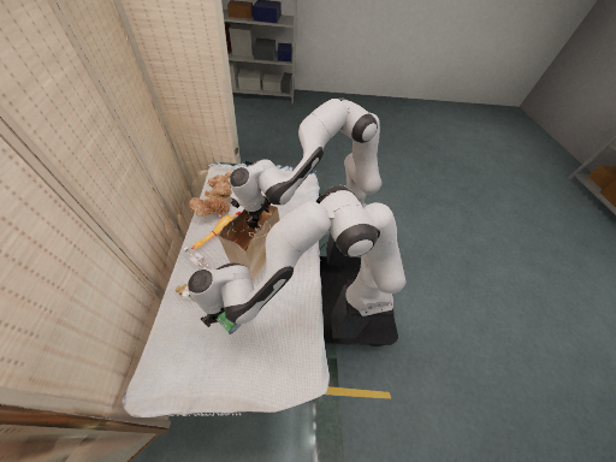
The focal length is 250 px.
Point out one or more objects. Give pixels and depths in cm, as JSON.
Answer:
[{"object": "clear bottle", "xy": [197, 261], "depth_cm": 120.4}, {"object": "brown plush toy", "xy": [220, 188], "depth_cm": 136.4}, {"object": "orange rubber chicken", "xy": [225, 218], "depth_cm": 136.1}]

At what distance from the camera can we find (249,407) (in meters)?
0.911

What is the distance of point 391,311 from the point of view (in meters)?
1.153

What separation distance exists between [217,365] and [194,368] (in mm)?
85

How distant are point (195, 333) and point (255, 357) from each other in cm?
27.6

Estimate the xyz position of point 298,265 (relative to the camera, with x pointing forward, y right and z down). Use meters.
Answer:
(1.290, -0.047, 0.177)

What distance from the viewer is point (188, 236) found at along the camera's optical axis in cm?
134.7

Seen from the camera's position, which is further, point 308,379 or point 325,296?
point 325,296

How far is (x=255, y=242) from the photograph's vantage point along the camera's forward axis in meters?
1.081

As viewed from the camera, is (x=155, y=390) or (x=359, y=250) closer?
(x=359, y=250)

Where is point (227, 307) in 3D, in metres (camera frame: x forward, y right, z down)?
(0.703, -0.225, 0.215)

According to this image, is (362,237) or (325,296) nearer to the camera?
(362,237)

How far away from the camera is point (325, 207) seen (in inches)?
25.88

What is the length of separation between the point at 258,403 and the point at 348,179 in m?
1.044

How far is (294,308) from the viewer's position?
1.149m

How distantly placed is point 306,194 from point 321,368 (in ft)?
3.288

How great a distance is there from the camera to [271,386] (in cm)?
95.5

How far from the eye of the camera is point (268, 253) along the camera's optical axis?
2.160 feet
